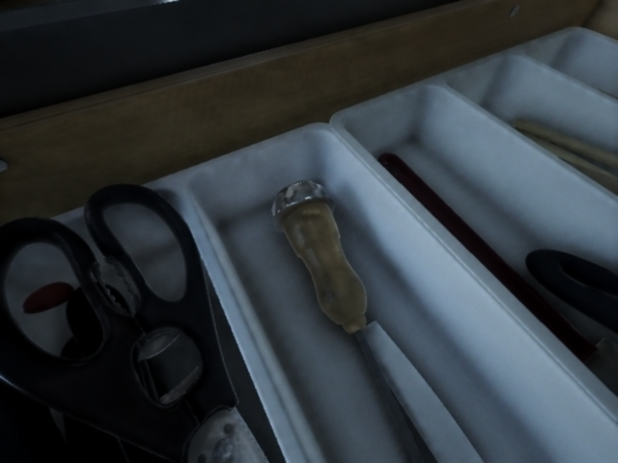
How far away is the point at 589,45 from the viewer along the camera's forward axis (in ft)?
0.778

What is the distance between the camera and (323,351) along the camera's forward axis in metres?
0.134

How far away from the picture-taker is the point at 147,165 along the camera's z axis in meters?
0.136

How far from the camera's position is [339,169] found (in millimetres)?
165

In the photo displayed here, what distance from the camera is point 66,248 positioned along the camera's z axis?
97mm

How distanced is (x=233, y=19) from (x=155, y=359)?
0.168m

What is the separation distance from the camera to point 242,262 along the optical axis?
0.522 ft

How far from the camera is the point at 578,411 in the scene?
0.091 metres

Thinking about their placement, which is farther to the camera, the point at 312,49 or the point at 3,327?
the point at 312,49

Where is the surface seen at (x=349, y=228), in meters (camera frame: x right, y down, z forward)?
(0.027, -0.002, 0.173)

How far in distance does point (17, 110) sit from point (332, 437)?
0.626 ft

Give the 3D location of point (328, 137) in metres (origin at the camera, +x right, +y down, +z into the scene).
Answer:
(0.012, -0.058, 0.160)

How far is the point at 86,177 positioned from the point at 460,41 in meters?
0.249

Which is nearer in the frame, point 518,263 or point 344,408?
point 344,408

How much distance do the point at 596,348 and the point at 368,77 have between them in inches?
7.54

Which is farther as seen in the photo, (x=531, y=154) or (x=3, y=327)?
(x=531, y=154)

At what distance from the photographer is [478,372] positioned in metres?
0.126
